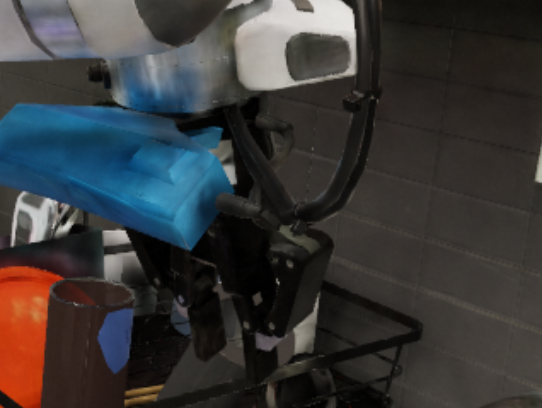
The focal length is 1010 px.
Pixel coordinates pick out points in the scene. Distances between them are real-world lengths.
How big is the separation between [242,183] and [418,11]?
475mm

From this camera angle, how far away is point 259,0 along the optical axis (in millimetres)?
468

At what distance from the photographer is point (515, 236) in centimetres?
89.1

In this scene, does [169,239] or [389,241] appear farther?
[389,241]

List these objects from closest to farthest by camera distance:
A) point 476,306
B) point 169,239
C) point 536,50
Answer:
point 169,239 < point 536,50 < point 476,306

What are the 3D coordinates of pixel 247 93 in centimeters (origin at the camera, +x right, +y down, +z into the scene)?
(-1.1, -5.3, 47.8)

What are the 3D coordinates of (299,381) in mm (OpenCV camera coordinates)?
(23, 150, 875)

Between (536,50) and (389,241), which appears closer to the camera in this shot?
(536,50)

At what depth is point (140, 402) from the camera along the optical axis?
86.7cm

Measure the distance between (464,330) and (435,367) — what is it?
5.0 centimetres

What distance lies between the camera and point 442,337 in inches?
37.43

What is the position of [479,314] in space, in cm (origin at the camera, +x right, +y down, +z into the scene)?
(18.5, 9.8, 92.3)

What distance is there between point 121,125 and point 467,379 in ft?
1.880

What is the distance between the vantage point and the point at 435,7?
2.997 feet

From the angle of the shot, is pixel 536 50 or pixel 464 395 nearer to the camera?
pixel 536 50

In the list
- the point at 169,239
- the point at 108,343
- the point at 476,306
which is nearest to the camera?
the point at 169,239

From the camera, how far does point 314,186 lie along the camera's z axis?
3.368ft

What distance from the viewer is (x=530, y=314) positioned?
89.1cm

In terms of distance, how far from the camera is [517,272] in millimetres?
894

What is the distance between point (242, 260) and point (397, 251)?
454 millimetres

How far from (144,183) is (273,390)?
17.91 inches

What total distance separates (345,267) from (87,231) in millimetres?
256

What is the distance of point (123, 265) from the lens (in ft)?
3.524
